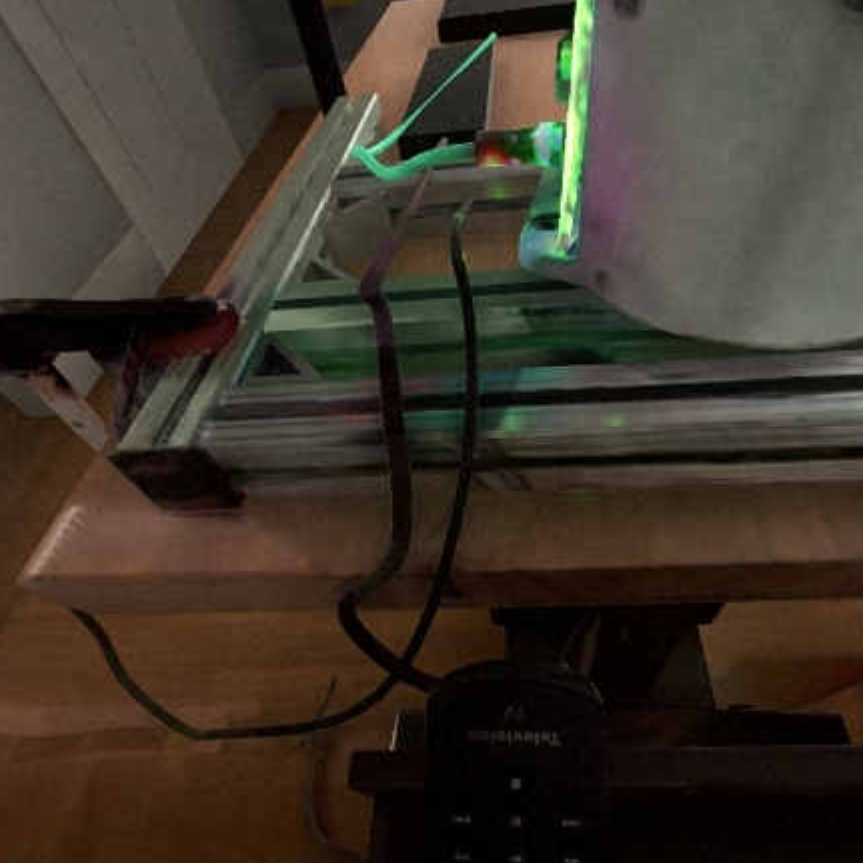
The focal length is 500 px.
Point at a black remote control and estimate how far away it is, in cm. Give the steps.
Pixel: (513, 775)
Endpoints: (426, 822), (606, 822)
Apparent size = 606 - 426 = 180 px
Actual size ~ 4.8 cm
Depth = focal length * actual size / apparent size = 500 * 4.8 / 180 = 13.3 cm
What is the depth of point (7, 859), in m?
0.758
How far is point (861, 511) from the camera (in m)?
0.194
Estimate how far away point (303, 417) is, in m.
0.201
